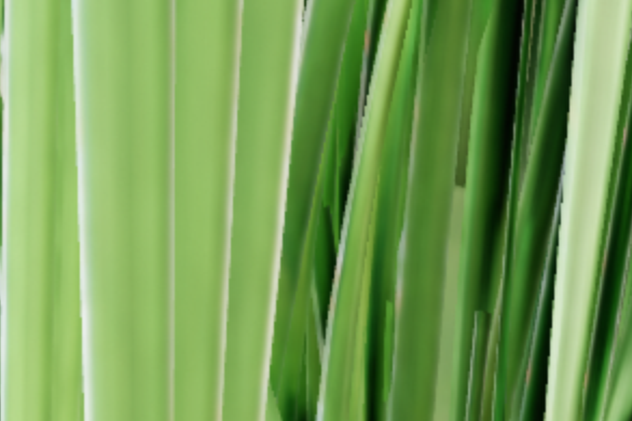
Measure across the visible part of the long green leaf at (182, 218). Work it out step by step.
Real size ≈ 1.3 cm
Endpoints: (80, 218), (284, 218)
Apparent size = 284 − 80 = 204 px
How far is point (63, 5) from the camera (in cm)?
11.4
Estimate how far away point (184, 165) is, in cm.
7.4
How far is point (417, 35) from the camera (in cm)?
12.1
